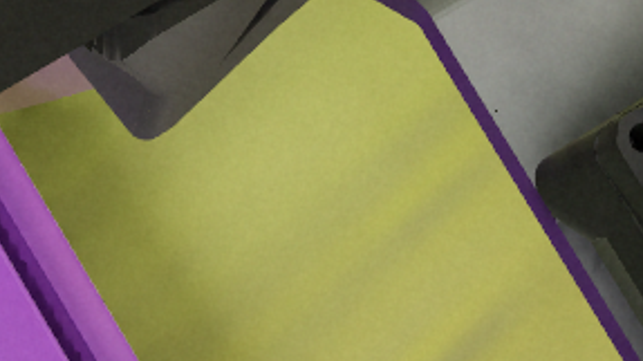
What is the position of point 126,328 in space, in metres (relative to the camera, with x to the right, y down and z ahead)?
(-0.024, 0.018, 0.486)

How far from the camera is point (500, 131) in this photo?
0.289m

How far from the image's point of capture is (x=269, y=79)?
49.7 cm

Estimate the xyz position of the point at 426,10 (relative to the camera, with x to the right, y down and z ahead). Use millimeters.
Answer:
(8, -13, 289)

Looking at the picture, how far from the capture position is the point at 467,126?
19.93 inches

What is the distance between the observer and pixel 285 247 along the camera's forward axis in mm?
495

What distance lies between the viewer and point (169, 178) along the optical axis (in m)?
0.491

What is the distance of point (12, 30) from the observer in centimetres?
31.7

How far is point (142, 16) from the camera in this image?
0.327 metres

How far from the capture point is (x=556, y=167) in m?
0.284

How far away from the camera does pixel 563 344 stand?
50.7 cm

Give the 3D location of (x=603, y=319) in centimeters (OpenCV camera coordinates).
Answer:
(2.1, 1.0, 29.1)
